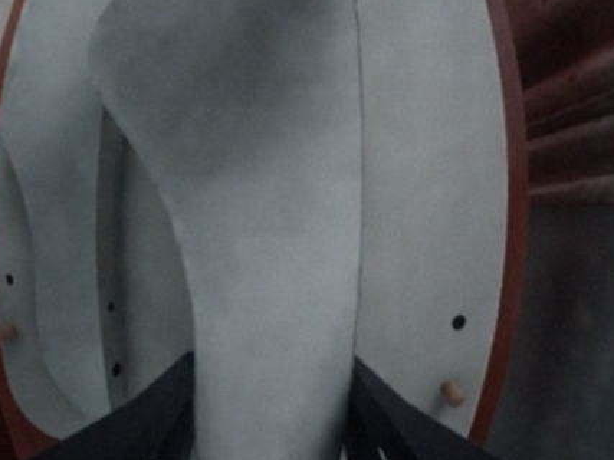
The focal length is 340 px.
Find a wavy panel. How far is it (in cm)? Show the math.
Position in the image: (269, 176)
Edges: (145, 166), (364, 151)
Size in pixels = √((364 − 145)² + (166 − 151)²) = 220 px
Actual size ≈ 5.7 cm
Distance from the camera = focal length × actual size / size in pixels = 340 × 5.7 / 220 = 8.8 cm
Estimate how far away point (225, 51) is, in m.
0.084
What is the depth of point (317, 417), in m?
0.087
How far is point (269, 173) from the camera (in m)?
0.085
